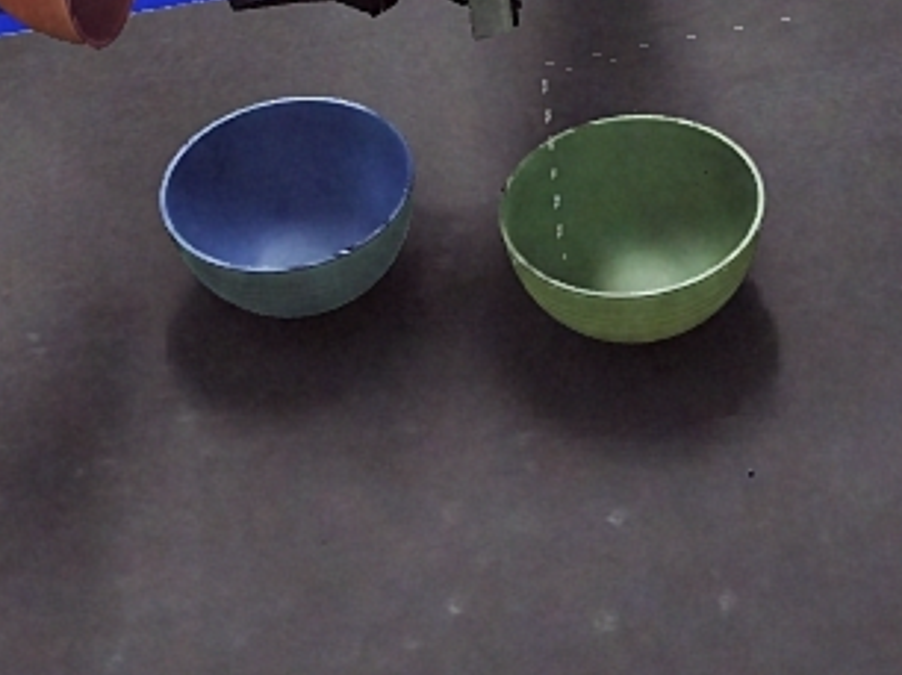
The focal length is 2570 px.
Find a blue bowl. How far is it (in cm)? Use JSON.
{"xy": [243, 187], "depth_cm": 153.8}
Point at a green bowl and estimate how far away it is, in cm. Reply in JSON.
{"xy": [670, 281], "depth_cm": 147.6}
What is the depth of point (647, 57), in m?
1.615
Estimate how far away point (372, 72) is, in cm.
163.9
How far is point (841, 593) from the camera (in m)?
1.314
